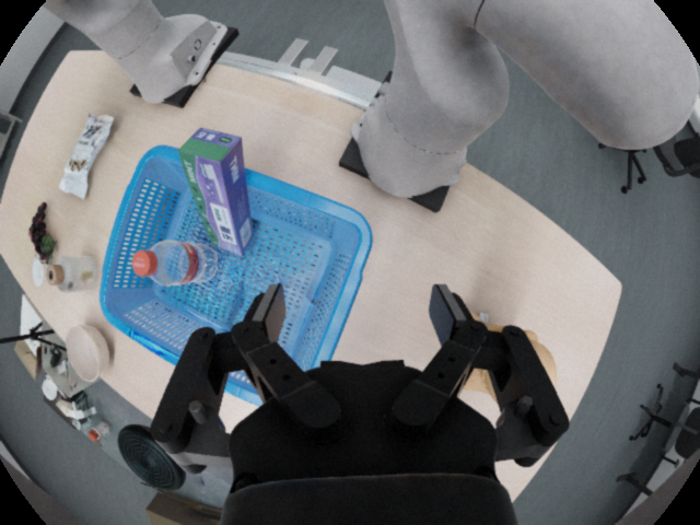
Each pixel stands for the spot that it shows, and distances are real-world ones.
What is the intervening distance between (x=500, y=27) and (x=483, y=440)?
0.588 ft

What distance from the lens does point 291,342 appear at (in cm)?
40.9

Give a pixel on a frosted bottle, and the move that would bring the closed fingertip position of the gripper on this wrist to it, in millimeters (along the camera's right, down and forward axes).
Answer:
[74, 268], offset (-507, -7, 165)

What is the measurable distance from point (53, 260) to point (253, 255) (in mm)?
558

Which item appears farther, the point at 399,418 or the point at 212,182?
the point at 212,182

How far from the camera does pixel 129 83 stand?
1.289 ft

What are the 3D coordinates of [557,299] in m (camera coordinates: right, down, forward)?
(0.410, 0.073, 0.437)

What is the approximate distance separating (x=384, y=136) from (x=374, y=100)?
0.083 metres

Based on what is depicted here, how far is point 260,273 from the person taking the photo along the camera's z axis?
1.334 ft

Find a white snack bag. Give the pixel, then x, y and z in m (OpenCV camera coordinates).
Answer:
[83,161], at (-0.569, -0.216, 0.366)

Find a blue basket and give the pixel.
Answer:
(121, 299)

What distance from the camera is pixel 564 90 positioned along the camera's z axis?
93 millimetres

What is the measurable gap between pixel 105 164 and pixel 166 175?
0.246 metres

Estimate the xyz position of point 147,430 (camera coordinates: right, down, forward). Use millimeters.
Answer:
(-734, 608, 679)

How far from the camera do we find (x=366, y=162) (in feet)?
1.263

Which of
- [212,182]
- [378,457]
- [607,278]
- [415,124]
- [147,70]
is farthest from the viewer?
[607,278]

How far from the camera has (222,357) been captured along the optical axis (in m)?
0.106

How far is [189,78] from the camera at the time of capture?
37.7cm

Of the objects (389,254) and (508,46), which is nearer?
(508,46)

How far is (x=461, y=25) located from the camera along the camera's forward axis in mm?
122

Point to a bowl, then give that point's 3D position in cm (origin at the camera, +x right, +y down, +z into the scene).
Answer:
[88,350], at (-56.0, 18.8, 38.0)
